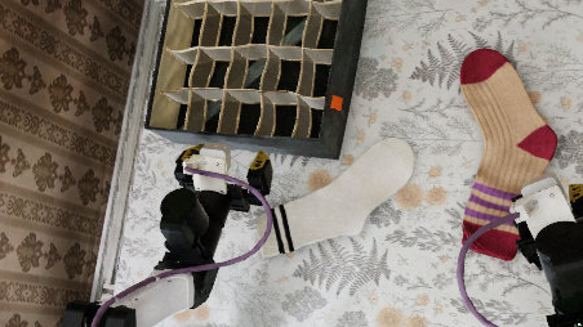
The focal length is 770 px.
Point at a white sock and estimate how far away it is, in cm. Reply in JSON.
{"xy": [292, 220], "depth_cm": 128.6}
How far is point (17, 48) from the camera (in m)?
1.25
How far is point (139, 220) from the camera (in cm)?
142.8
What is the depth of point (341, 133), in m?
1.26
